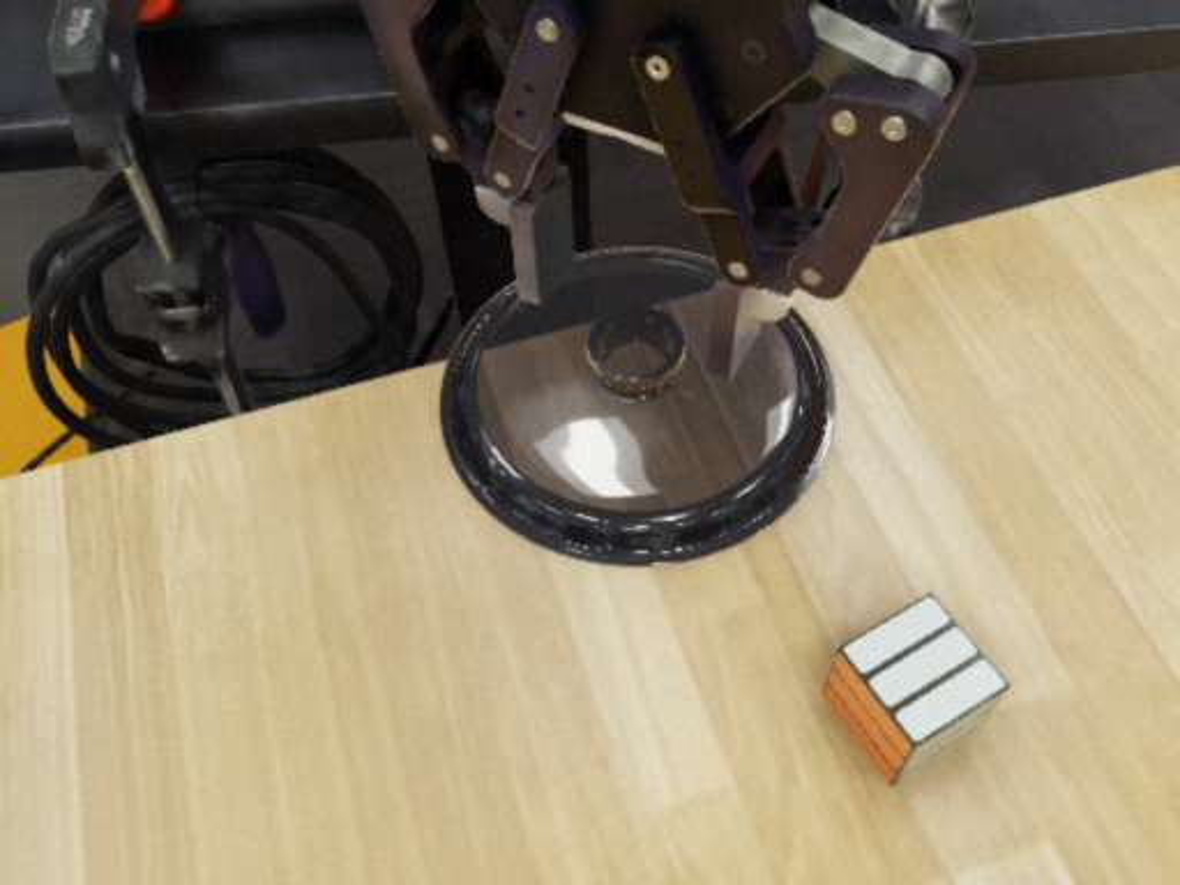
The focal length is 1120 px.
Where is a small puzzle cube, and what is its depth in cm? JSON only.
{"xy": [939, 671], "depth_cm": 26.9}
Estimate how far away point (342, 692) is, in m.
0.303
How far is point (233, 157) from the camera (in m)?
0.443
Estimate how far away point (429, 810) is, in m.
0.284
